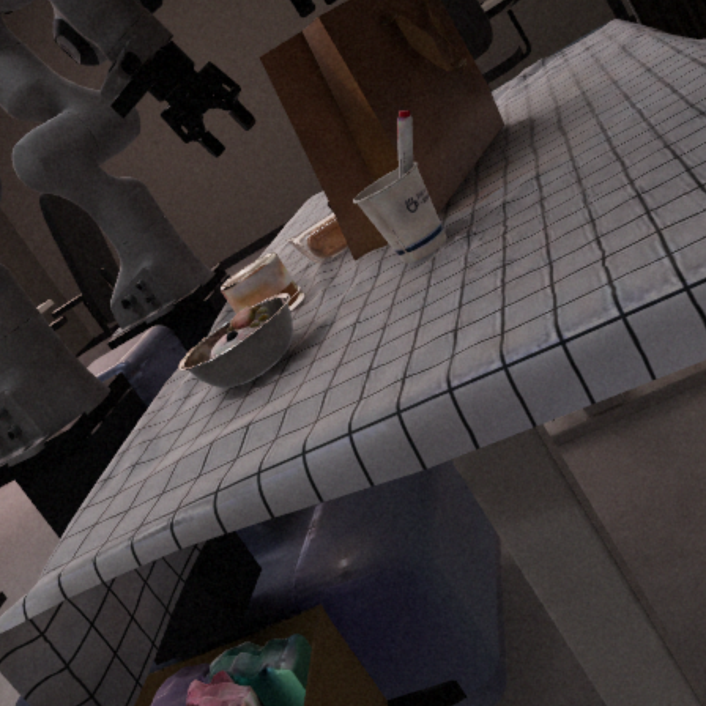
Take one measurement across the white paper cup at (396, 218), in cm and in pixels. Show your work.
True span: about 6.0 cm
Edge pixels: (378, 228), (431, 202)
Span in the image = sqrt((431 - 378)^2 + (228 - 202)^2) = 59 px
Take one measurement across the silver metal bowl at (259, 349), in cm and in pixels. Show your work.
True span: about 11.0 cm
Edge pixels: (198, 378), (291, 316)
Span in the image = sqrt((291 - 198)^2 + (378 - 316)^2) = 112 px
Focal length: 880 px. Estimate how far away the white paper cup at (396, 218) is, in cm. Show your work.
Distance from the camera = focal length * true span / span in the image = 880 * 6.0 / 59 = 89.5 cm
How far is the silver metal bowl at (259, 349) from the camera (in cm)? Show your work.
Distance from the camera = focal length * true span / span in the image = 880 * 11.0 / 112 = 86.4 cm
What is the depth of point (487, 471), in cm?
78.2
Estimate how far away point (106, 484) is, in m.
0.841
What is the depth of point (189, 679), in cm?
119.6
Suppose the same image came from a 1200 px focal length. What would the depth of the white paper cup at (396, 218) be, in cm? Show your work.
Distance from the camera = focal length * true span / span in the image = 1200 * 6.0 / 59 = 122.0 cm
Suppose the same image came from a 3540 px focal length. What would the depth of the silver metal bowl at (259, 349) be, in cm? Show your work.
Distance from the camera = focal length * true span / span in the image = 3540 * 11.0 / 112 = 347.7 cm
